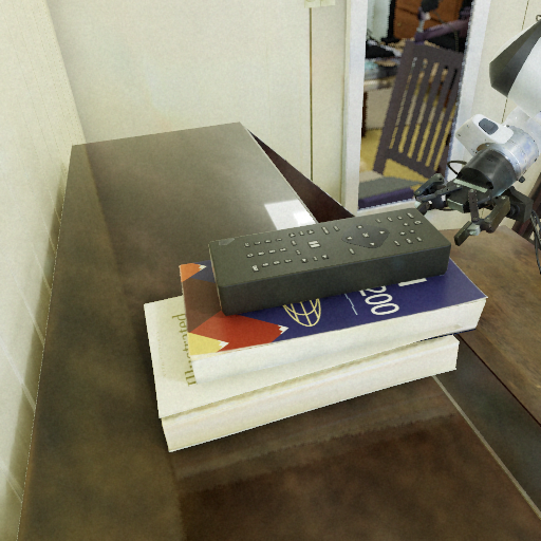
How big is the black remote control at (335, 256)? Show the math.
Real size ≈ 15.6 cm
Edges: (214, 279), (445, 237)
Size in the image = √((445 - 214)² + (279 - 237)²) = 235 px
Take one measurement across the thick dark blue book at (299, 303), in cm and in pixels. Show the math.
Real size ≈ 19.0 cm
Edges: (186, 325), (462, 272)
Size in the image = √((462 - 186)² + (325 - 272)²) = 281 px
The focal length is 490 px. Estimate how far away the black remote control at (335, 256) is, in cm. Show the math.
Depth = focal length · real size / size in the image = 490 · 15.6 / 235 = 32.5 cm
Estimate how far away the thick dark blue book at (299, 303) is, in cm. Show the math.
Depth = focal length · real size / size in the image = 490 · 19.0 / 281 = 33.1 cm
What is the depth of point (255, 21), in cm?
113.3
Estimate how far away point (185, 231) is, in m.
0.52
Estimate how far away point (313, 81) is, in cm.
124.1
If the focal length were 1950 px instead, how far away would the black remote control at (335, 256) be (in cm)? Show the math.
Depth = focal length · real size / size in the image = 1950 · 15.6 / 235 = 129.4 cm
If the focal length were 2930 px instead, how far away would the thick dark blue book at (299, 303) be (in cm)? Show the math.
Depth = focal length · real size / size in the image = 2930 · 19.0 / 281 = 198.1 cm
